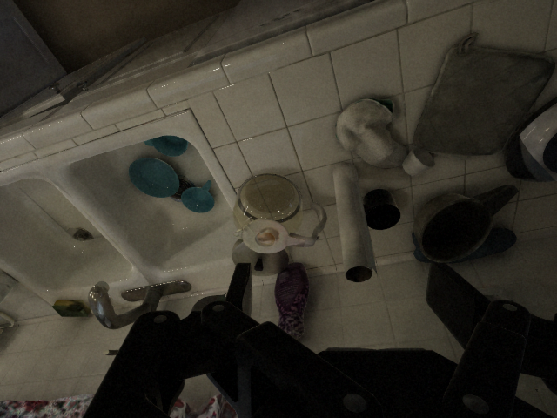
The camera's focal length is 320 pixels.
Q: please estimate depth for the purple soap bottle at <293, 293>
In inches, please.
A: 33.0 inches
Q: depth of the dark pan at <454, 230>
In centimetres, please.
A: 78.1 centimetres
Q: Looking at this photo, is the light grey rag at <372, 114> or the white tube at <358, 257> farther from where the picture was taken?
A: the light grey rag
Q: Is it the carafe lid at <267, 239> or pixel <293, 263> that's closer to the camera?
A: the carafe lid at <267, 239>
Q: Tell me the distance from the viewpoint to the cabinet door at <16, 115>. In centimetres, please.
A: 91.0 centimetres
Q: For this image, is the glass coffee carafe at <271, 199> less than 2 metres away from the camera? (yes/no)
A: yes
